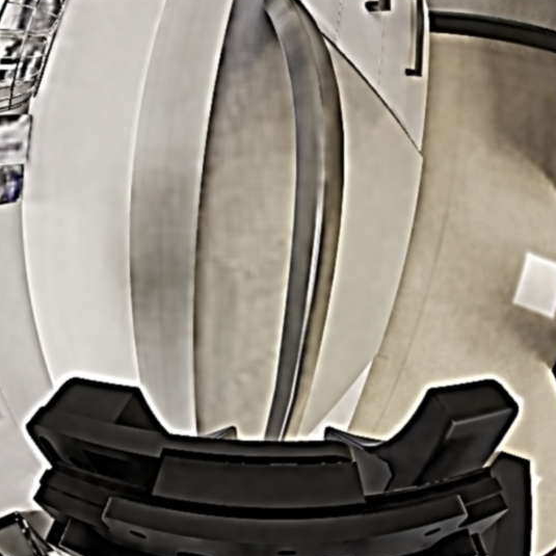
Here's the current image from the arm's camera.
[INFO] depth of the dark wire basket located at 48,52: 25.1 cm.
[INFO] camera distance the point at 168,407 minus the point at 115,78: 5.2 cm.
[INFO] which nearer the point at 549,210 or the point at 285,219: The point at 285,219.
